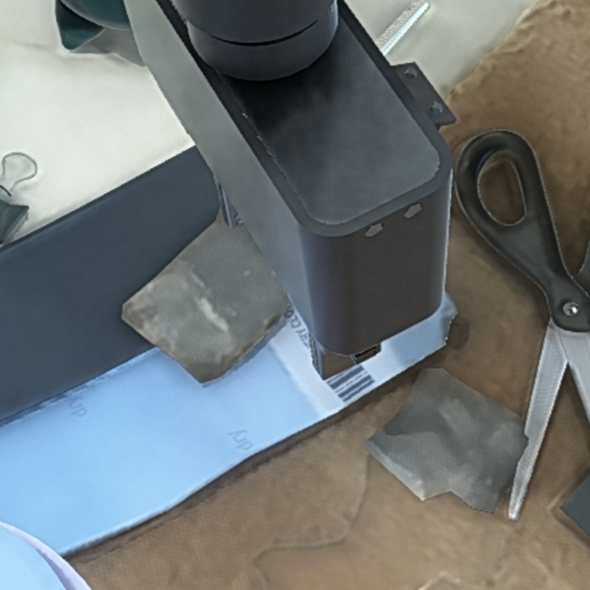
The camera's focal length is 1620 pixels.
How far is the dark grey scrap located at [438, 451] away from the black-handled scissors located at [526, 243]? Reply in plain English.
Answer:
The vector from the dark grey scrap located at [438, 451] to the black-handled scissors located at [526, 243] has a length of 9.6 cm.
For this image, determine the depth of the black-handled scissors located at [526, 243]. Reply in plain English.
Answer:
From the lens, the black-handled scissors located at [526, 243] is about 65.3 cm away.
Distance of the thin silvery rod located at [391, 39] from camera < 40 cm? Answer yes or no.
Answer:
no
Q: distance between the spot at pixel [434, 426] and the thin silvery rod located at [391, 39]? Reply in plain English.
Answer:
distance from the spot at pixel [434, 426] to the thin silvery rod located at [391, 39] is roughly 18.7 cm
The spot at pixel [235, 433] is further than the spot at pixel [339, 135] by how much? Reply in plain English.
Answer:
The spot at pixel [235, 433] sits deeper in the scene than the spot at pixel [339, 135], by 19.0 cm.
How far does the dark grey scrap located at [438, 451] lie from the point of view of this shot? Reply in plain English.
Answer:
The z-distance from the camera to the dark grey scrap located at [438, 451] is 61.9 cm.
